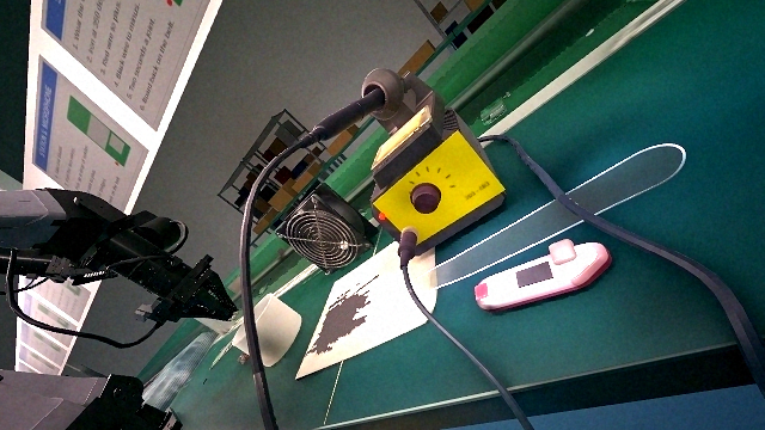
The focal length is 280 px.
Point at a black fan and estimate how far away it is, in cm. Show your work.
Location: (301, 232)
Endpoints: (297, 206), (356, 257)
Apparent size = sqrt((356 - 297)^2 + (257 - 206)^2) = 78 px
Physical size ≈ 12.6 cm
Depth = focal length * physical size / apparent size = 280 * 12.6 / 78 = 45.2 cm
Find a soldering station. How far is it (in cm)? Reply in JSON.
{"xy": [445, 185], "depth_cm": 25.9}
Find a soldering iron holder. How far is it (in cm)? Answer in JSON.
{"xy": [398, 114], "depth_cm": 31.3}
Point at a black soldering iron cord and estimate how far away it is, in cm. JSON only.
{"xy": [248, 223], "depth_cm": 14.3}
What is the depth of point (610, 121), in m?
0.236
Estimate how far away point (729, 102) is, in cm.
17.0
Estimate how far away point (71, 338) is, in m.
1.119
